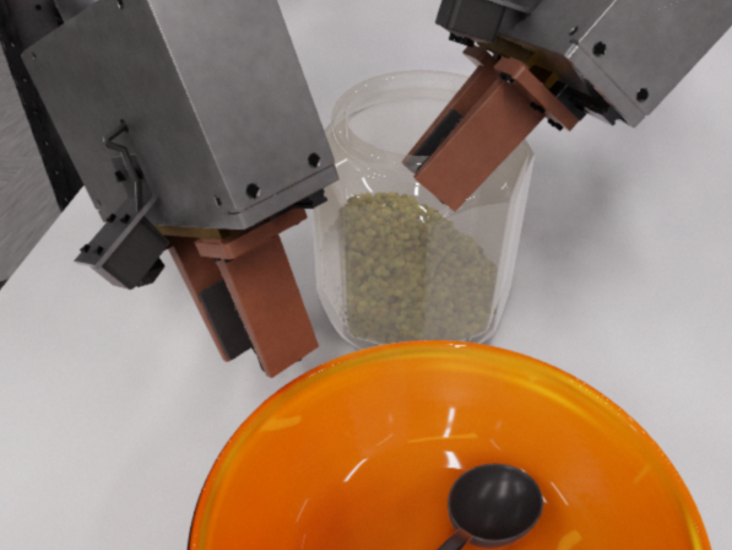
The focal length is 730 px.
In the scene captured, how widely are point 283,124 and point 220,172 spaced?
0.029 m

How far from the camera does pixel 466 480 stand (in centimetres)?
34.5

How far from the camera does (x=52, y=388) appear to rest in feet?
1.417

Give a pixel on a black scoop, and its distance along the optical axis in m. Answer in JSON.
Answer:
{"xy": [491, 505], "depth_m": 0.347}

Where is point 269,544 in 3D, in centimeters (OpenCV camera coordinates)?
(-4.2, 11.8, 32.0)

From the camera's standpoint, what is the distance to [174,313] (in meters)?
0.479

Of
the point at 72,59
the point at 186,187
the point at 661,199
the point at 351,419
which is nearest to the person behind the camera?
the point at 186,187

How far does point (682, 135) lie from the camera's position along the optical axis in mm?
636

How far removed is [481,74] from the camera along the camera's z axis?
35.2 cm

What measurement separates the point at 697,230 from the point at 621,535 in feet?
0.964

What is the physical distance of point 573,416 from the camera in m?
0.341

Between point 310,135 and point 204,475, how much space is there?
21.1cm

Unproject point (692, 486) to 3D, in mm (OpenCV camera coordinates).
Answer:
(166, 108, 370)

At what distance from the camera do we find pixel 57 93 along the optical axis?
12.40 inches

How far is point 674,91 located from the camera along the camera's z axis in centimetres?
69.8

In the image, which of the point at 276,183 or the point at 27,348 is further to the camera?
the point at 27,348

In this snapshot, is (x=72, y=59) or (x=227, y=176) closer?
(x=227, y=176)

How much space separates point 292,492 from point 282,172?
0.163m
